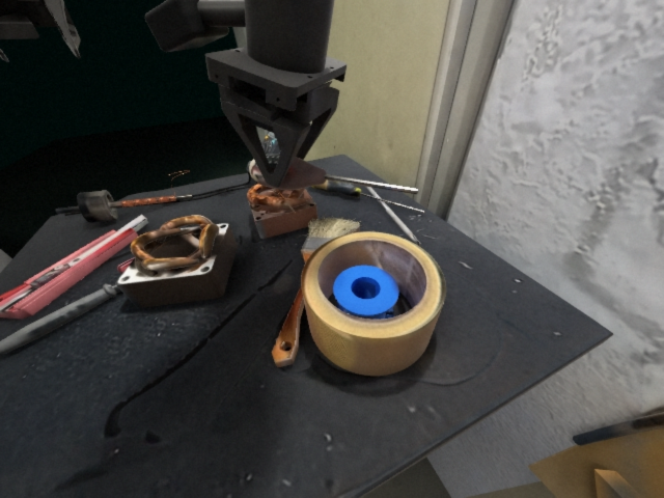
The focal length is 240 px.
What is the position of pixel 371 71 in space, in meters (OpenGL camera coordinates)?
(0.064, 0.286, -0.384)

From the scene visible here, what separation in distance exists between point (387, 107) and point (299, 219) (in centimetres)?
24.1

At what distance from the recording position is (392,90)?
1.169 feet

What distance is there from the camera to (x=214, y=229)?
22.8 cm

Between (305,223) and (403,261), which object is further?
(305,223)

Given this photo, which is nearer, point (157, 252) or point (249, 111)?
point (249, 111)

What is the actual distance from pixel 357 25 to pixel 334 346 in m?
0.479

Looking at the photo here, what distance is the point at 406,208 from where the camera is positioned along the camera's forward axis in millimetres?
331

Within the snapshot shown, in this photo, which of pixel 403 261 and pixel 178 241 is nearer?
pixel 403 261

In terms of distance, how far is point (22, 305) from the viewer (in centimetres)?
22.1

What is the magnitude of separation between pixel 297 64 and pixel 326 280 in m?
0.159

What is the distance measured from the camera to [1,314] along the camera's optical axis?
0.223m

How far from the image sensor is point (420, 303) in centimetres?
15.3

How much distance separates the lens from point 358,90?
0.433 meters

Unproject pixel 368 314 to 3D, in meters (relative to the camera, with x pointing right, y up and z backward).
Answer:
(0.026, -0.046, -0.166)

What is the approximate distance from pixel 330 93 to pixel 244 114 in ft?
0.249

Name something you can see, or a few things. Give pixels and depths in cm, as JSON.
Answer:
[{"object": "square metal stator housing", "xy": [194, 255], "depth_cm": 21.1}, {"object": "yellow masking tape roll", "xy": [349, 342], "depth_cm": 14.6}, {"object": "red utility knife", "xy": [46, 292], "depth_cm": 23.5}, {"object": "paintbrush", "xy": [285, 334], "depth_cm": 18.6}]

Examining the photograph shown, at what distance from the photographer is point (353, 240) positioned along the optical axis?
8.18 inches
